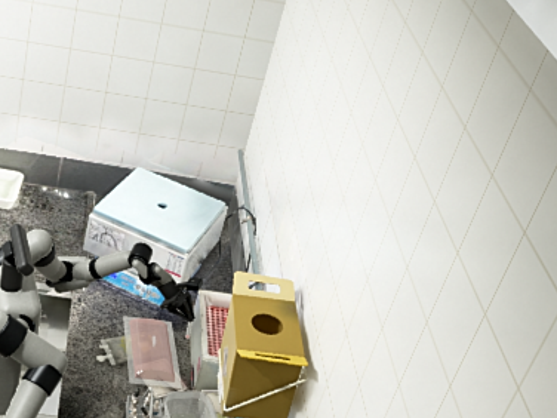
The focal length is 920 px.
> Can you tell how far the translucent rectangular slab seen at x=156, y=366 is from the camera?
2.89 m.
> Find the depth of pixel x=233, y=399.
2.36 m.
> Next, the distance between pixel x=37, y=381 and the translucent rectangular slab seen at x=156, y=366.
0.64 m.
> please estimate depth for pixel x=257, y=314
2.40 m.
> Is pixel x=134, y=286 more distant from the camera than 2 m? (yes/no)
Yes.
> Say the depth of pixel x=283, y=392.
2.36 m.
